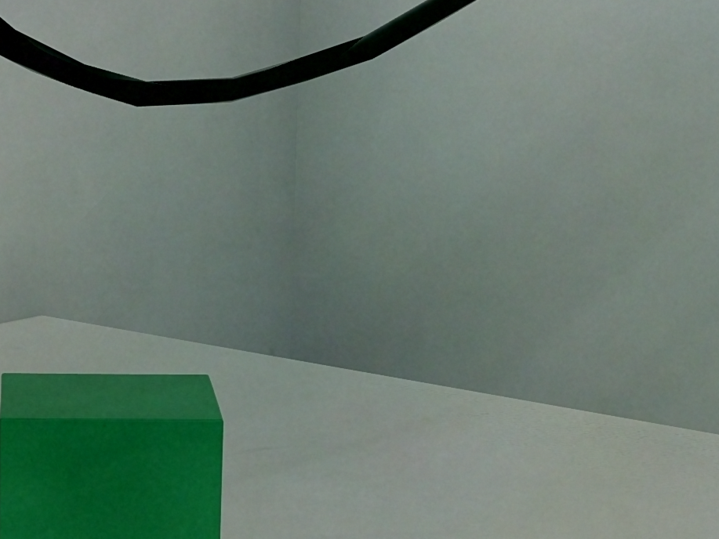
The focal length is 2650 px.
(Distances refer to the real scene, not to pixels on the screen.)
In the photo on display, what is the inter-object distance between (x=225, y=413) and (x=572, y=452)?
11.2 cm

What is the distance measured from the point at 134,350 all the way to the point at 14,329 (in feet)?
0.18

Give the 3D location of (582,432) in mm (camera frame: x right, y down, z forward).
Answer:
(69, 50, 820)

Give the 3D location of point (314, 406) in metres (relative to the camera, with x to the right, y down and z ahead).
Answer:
(-0.014, 0.044, 0.842)

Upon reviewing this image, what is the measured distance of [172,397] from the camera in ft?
2.02

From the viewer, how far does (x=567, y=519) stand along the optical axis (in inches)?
28.19

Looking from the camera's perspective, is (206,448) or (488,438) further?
(488,438)

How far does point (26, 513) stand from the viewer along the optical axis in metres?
0.59

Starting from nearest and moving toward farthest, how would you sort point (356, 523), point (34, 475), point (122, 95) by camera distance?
1. point (122, 95)
2. point (34, 475)
3. point (356, 523)

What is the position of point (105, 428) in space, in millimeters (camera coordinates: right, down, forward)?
(-57, 36, 593)

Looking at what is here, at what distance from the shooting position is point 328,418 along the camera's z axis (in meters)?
0.83

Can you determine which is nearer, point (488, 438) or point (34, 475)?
point (34, 475)

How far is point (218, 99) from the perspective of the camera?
20.05 inches

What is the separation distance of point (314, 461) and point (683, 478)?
0.11 metres

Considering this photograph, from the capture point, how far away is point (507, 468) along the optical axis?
77.0 centimetres

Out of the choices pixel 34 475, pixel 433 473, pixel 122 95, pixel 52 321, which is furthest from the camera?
pixel 52 321

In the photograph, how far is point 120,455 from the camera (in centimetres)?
59.4

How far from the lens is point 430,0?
0.53m

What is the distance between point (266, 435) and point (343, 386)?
7.7 cm

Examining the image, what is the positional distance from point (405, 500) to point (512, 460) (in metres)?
0.06

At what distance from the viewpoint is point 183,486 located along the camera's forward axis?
597 millimetres

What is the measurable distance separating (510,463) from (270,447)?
71 millimetres

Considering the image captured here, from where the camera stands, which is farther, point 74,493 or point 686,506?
point 686,506
